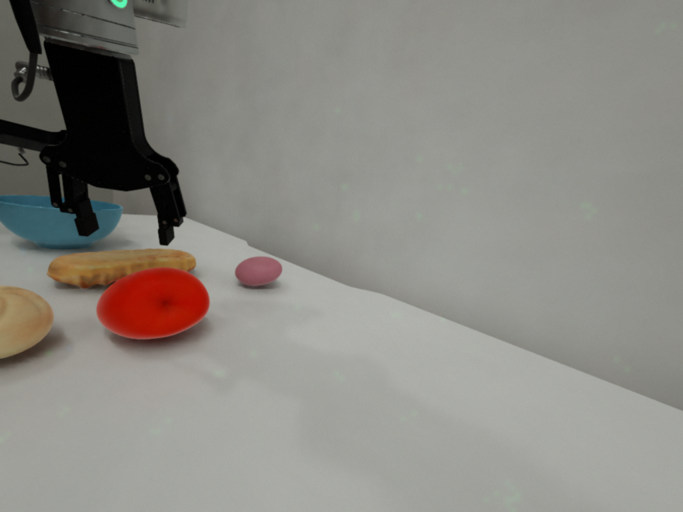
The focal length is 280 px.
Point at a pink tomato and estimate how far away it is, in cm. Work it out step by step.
Location: (265, 270)
Edge pixels: (234, 271), (282, 271)
Apparent size = 282 - 234 = 48 px
True size ~ 6.7 cm
Distance from the camera = focal length * true size / apparent size = 280 * 6.7 / 48 = 39.1 cm
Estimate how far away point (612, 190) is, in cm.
29.9
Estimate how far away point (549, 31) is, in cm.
32.4
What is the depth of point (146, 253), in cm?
37.3
